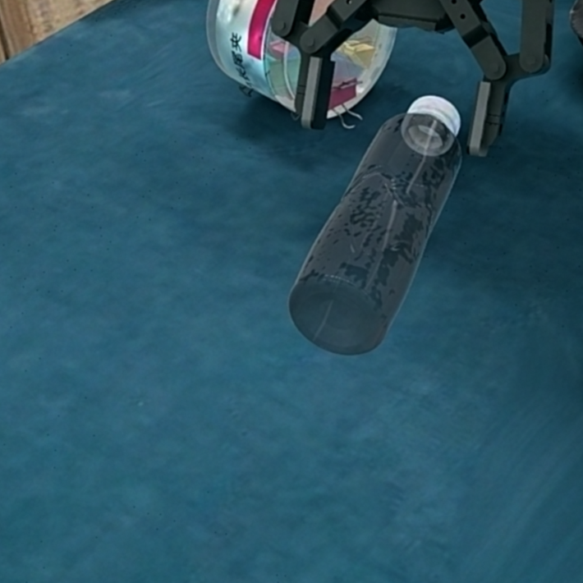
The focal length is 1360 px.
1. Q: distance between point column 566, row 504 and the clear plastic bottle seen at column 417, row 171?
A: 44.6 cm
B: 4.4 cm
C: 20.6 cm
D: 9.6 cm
C
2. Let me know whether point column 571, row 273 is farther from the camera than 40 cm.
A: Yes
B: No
A
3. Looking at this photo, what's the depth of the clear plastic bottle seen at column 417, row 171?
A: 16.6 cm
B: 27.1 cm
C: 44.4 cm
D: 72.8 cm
D
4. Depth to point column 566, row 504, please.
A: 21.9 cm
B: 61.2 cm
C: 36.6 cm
B
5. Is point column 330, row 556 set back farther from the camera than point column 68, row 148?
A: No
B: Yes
A
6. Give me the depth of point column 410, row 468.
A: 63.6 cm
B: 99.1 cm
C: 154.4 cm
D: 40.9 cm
A
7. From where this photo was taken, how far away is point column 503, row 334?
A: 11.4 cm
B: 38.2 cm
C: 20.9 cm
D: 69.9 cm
D
